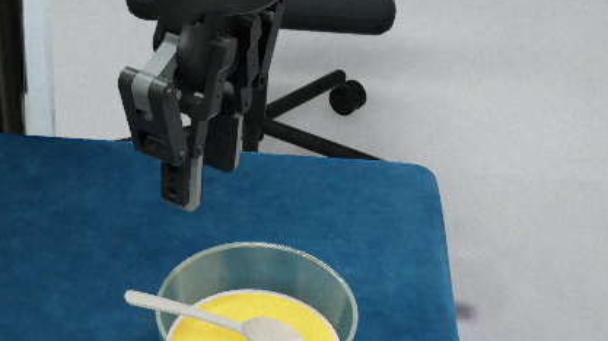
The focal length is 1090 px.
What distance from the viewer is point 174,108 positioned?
1.725ft

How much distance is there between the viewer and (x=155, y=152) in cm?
55.1

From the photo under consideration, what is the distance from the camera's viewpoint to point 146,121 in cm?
53.1

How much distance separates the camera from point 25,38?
118.6cm

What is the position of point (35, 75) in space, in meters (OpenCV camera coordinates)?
(-0.298, -0.106, 1.218)

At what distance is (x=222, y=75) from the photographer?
21.75 inches

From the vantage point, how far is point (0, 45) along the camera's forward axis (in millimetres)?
1177

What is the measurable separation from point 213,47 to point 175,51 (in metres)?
0.025

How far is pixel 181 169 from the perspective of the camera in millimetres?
575

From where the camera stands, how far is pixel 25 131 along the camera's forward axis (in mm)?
1259

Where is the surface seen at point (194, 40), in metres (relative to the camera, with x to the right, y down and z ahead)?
(-0.052, -0.062, 0.524)

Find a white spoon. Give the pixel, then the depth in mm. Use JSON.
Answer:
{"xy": [287, 338], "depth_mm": 743}
